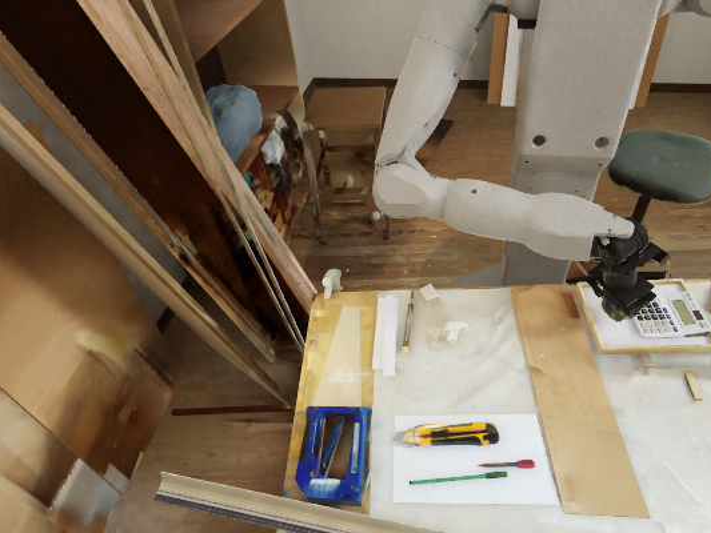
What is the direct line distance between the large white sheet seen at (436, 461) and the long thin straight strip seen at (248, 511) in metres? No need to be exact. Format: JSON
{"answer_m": 0.3}
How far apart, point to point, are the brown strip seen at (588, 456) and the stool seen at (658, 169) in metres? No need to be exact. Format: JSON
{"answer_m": 1.3}
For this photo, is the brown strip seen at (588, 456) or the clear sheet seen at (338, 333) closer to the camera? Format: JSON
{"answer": "brown strip"}
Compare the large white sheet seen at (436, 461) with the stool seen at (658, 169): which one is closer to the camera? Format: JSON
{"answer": "large white sheet"}
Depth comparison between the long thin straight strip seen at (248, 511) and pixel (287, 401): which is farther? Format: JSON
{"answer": "pixel (287, 401)"}
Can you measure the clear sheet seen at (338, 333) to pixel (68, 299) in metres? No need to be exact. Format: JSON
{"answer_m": 0.9}
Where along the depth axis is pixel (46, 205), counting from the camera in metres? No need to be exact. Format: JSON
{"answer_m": 1.4}
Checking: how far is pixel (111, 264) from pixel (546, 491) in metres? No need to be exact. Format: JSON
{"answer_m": 1.5}
